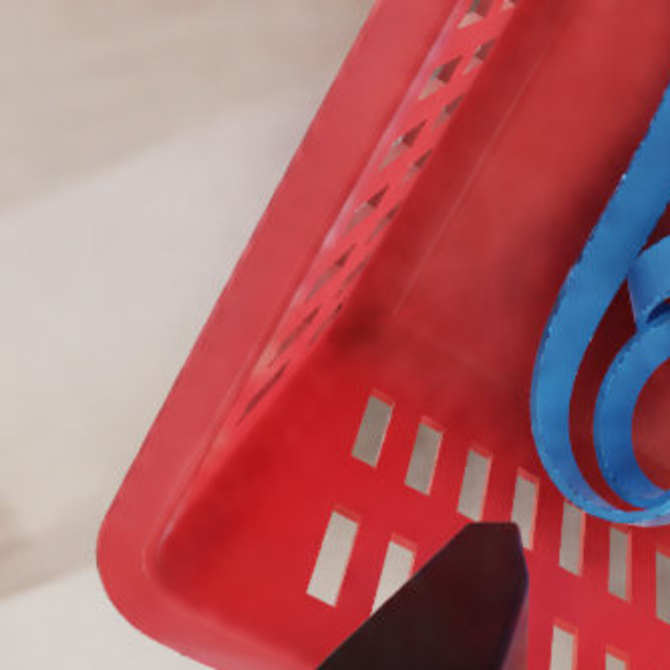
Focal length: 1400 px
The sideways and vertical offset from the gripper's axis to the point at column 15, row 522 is 78 millimetres to the left and 28 millimetres down.
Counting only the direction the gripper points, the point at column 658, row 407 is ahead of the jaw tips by 71 millimetres.
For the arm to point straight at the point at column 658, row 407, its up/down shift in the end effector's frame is 12 millimetres down.
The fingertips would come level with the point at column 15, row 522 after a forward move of 73 millimetres.
